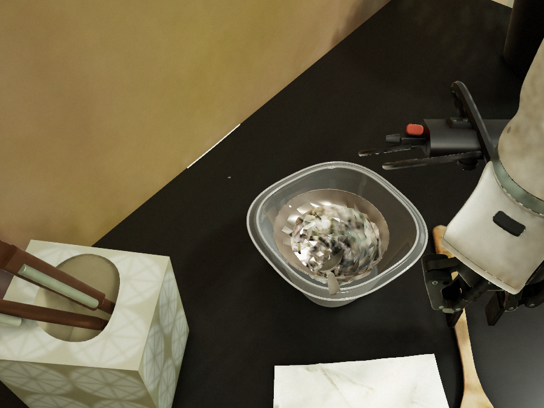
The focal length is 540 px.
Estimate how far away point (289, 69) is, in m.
0.808
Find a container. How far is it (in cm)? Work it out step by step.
Location: (329, 222)
Edges: (283, 205), (378, 262)
Apparent size = sqrt((378 - 283)^2 + (262 - 205)^2) = 111 px
True size: about 11.9 cm
Distance = focal length * true size / apparent size = 540 * 11.9 / 111 = 57.9 cm
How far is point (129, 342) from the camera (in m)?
0.406
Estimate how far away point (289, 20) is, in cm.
74.6
